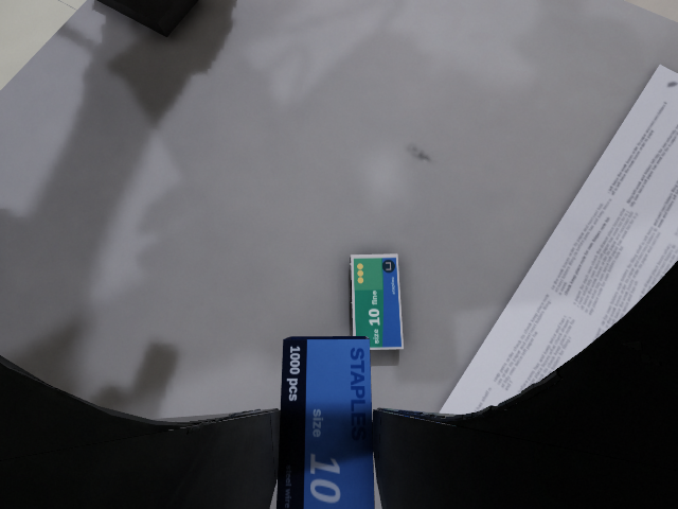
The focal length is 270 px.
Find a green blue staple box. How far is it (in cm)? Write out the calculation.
Location: (376, 278)
Edge pixels: (375, 254), (378, 349)
Apparent size = sqrt((378 - 375)^2 + (349 - 254)^2) = 95 px
Actual size ≈ 5.2 cm
Distance from the camera = focal length * actual size / apparent size = 270 * 5.2 / 95 = 14.8 cm
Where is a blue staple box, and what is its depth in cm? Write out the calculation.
Location: (321, 475)
Edge pixels: (279, 422), (371, 422)
Apparent size = 371 - 279 = 92 px
Actual size ≈ 2.8 cm
Distance from the camera = focal length * actual size / apparent size = 270 * 2.8 / 92 = 8.2 cm
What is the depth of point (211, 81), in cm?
19.5
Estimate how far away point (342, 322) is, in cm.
16.1
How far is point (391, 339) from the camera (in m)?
0.14
